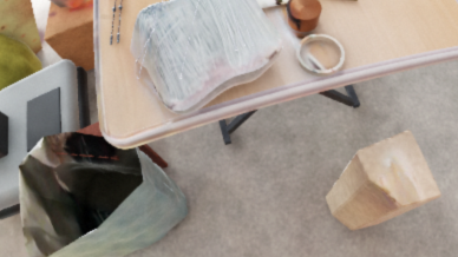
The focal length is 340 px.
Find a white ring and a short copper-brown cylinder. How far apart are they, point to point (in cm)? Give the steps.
White ring: pixel (325, 73), depth ~ 51.6 cm
Short copper-brown cylinder: pixel (302, 17), depth ~ 51.5 cm
Offset in the image plane ~ 10.2 cm
Depth offset = 51.6 - 51.5 = 0.1 cm
Straight-line distance = sqrt(offset in the image plane**2 + depth offset**2) = sqrt(10.2**2 + 0.1**2) = 10.2 cm
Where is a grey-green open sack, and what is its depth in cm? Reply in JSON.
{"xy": [105, 201], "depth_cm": 92.6}
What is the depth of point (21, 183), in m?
0.66
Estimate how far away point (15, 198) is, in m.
0.92
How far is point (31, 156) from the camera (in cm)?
68.8
